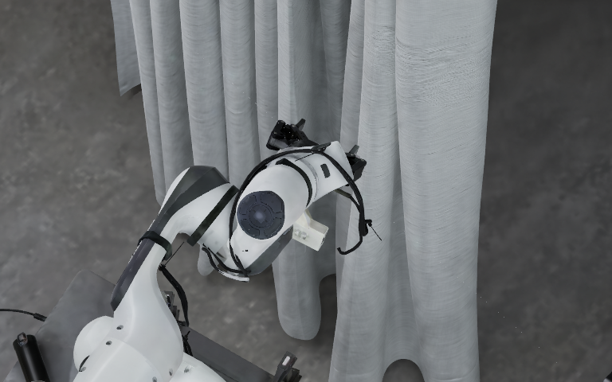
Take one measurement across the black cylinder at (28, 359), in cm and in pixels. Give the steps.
True size: about 4.0 cm
Opposite edges: (19, 362), (41, 355)
Size in pixels = sqrt((41 - 19)^2 + (362 - 355)^2) = 23 px
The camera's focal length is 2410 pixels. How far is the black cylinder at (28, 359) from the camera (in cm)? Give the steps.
Distance from the camera = focal length * true size / size in pixels = 2410 * 4.0 / 23 = 419.1 cm
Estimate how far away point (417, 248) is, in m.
4.188
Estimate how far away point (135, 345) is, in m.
3.351
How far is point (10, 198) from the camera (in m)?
5.218
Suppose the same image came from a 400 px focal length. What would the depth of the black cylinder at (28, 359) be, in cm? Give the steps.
Distance from the camera = focal length * true size / size in pixels = 400 * 4.0 / 23 = 69.6 cm
